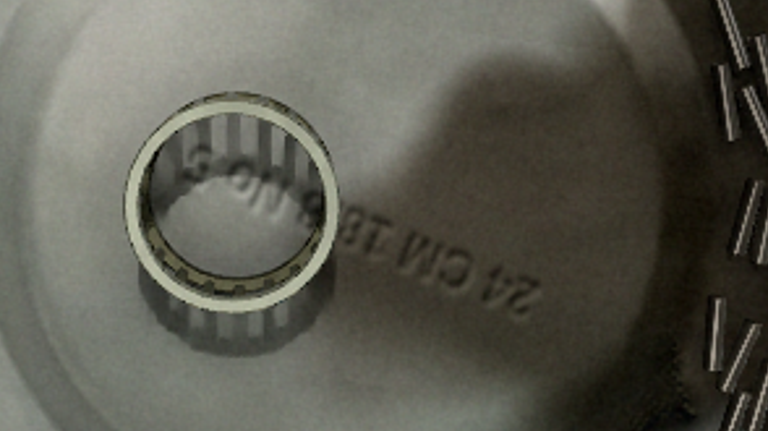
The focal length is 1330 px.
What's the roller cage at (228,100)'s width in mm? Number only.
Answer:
33
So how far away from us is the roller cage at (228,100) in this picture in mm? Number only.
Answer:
202
